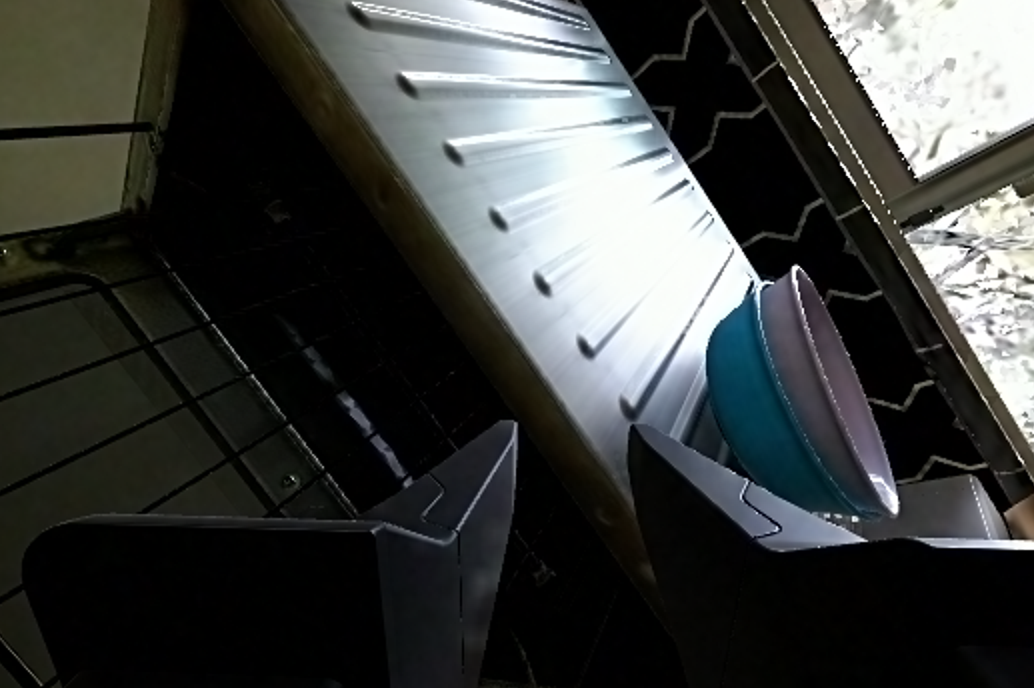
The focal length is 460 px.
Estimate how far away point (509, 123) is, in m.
0.20
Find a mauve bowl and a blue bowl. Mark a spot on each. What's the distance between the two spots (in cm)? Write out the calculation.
Mauve bowl: at (825, 425), depth ≈ 16.9 cm
Blue bowl: at (761, 419), depth ≈ 18.6 cm
Difference in the image plane ≈ 1.5 cm
Depth difference = 18.6 − 16.9 = 1.7 cm
Distance = √(difference in the image plane² + depth difference²) = √(1.5² + 1.7²) = 2.3 cm
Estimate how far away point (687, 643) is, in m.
0.07
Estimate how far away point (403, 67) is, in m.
0.17
